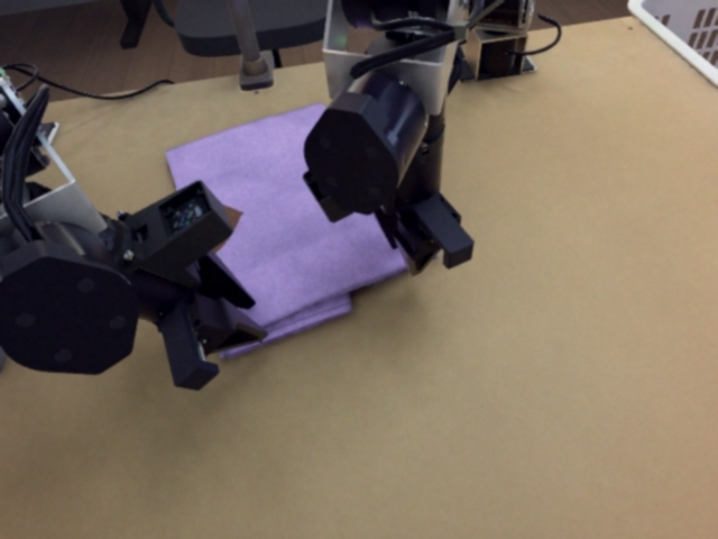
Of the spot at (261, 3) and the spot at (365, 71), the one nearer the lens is the spot at (365, 71).
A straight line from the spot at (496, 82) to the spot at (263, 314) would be 479 mm long.
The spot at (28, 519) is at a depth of 354 mm.
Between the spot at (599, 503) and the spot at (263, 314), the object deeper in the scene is the spot at (263, 314).
